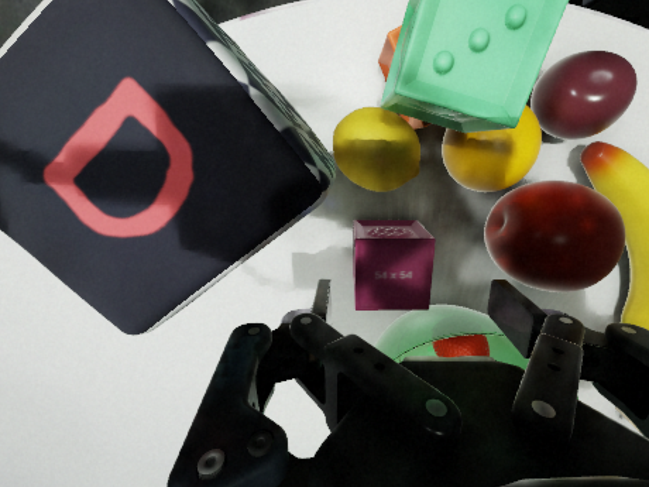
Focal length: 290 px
Depth-wise, of pixel (196,332) and the green cube at (477,83), the nearer is the green cube at (477,83).
The range from the camera to the dark purple plum at (570,88) is 0.160 m.
In camera coordinates, pixel (342,435) has a depth of 0.071 m.
The depth of the red apple at (549,219) is 0.163 m.
The camera sees the pink block at (408,260) at a depth of 0.194 m.
